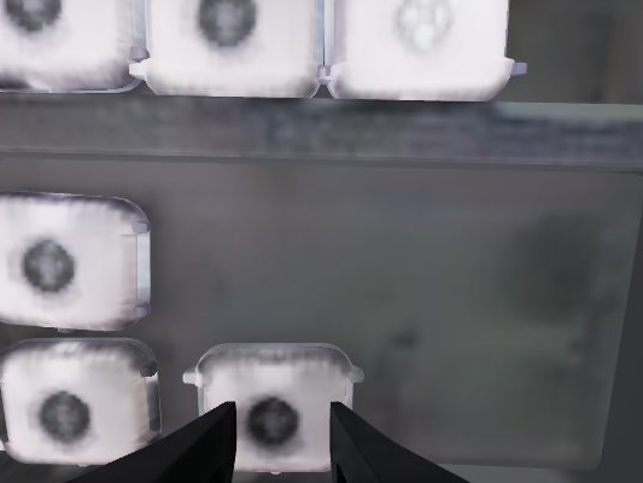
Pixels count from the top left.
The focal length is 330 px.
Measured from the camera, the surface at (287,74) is 7.7 cm away.
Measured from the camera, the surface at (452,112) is 7.4 cm away.
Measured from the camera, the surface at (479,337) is 10.2 cm away.
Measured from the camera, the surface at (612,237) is 9.9 cm away.
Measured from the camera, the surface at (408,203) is 9.5 cm away.
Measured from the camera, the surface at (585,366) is 10.4 cm away.
